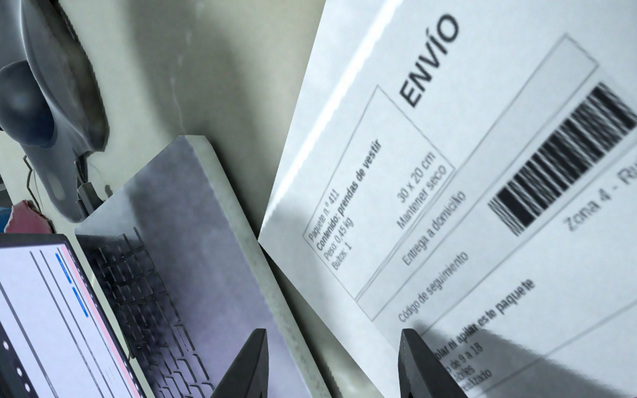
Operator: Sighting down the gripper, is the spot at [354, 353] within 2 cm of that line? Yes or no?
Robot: no
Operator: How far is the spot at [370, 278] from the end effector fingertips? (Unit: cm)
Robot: The gap from the gripper tips to the spot at [370, 278] is around 3.8 cm.
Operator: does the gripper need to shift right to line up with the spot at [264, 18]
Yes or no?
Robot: no
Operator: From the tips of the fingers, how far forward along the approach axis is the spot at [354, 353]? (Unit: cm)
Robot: Counting only the direction the gripper points, the spot at [354, 353] is ahead of the jaw tips by 3.4 cm.
